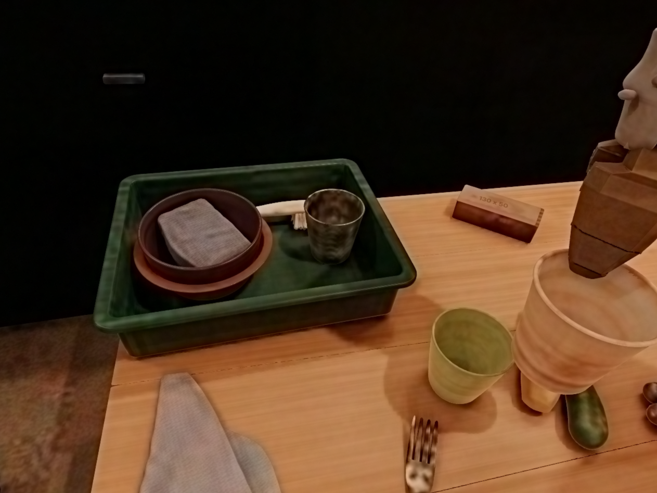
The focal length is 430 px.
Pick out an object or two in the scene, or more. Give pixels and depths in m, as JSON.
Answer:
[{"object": "rectangular block", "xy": [482, 206], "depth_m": 0.653}, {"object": "silver fork", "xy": [420, 475], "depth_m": 0.389}, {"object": "green cup", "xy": [485, 354], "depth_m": 0.454}, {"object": "orange bowl", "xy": [267, 243], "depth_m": 0.526}]

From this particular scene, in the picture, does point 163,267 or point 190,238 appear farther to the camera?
point 190,238

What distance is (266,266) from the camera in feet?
1.88

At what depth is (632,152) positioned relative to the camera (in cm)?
27.3

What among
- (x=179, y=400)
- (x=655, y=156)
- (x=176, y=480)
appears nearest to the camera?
(x=655, y=156)

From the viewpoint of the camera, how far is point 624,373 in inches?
19.19

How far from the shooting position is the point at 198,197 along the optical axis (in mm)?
555

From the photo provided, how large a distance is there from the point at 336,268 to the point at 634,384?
369 mm

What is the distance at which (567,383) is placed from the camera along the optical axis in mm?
328

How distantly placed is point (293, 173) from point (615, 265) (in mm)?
431

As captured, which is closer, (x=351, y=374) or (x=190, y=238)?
(x=351, y=374)

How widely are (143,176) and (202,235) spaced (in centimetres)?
15.6

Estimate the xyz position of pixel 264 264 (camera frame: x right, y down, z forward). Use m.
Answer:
(-0.087, 0.024, 0.578)

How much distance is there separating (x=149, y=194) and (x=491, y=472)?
0.53 metres

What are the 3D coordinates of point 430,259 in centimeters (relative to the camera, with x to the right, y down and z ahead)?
(14.6, 1.9, 61.0)

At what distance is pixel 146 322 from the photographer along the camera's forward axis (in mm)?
406

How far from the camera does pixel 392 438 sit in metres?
0.42

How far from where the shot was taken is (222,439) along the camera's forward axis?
1.302 ft
